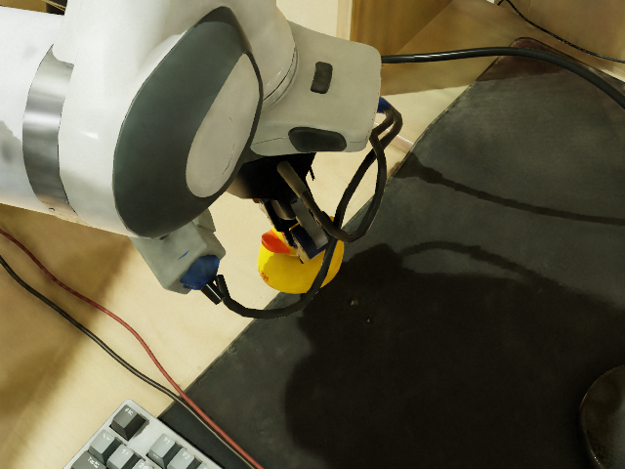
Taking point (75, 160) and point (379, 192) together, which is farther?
point (379, 192)

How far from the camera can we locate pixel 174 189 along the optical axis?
1.180 feet

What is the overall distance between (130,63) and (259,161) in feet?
0.541

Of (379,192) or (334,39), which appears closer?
(379,192)

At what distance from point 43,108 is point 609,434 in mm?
489

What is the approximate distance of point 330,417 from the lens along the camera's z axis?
66.0 cm

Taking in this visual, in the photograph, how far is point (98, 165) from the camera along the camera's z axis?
1.133 feet

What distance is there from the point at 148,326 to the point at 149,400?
2.73 inches

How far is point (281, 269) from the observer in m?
0.659

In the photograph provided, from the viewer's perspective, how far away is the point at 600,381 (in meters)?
0.660

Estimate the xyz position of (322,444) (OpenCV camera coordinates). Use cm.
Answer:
(0.8, 16.4, 64.6)

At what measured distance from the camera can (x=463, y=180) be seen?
795mm

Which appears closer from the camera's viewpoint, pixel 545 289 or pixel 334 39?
pixel 334 39

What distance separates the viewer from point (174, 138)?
0.349 metres

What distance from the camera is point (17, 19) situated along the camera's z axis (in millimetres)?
380

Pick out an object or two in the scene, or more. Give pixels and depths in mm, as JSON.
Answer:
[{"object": "red mouse cable", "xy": [157, 364], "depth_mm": 686}, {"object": "keyboard cable", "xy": [232, 449], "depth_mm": 636}]

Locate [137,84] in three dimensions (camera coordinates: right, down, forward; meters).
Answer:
(-0.073, -0.062, 0.344)

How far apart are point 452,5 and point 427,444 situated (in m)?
0.534
